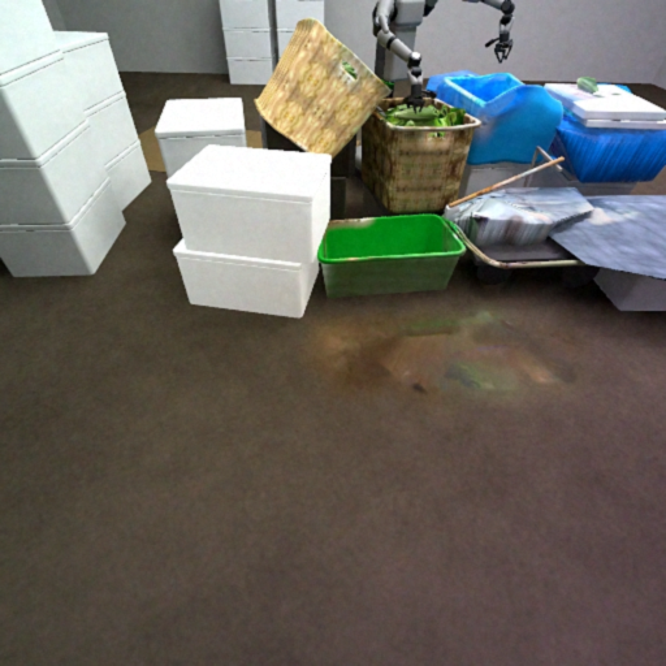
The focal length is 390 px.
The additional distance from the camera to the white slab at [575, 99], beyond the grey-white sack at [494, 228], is 0.28 m.
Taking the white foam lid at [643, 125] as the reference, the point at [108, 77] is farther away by 0.33 m.
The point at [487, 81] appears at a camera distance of 2.40 m.
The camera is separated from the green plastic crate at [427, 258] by 1.83 m.
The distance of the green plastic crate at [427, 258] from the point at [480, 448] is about 0.88 m.
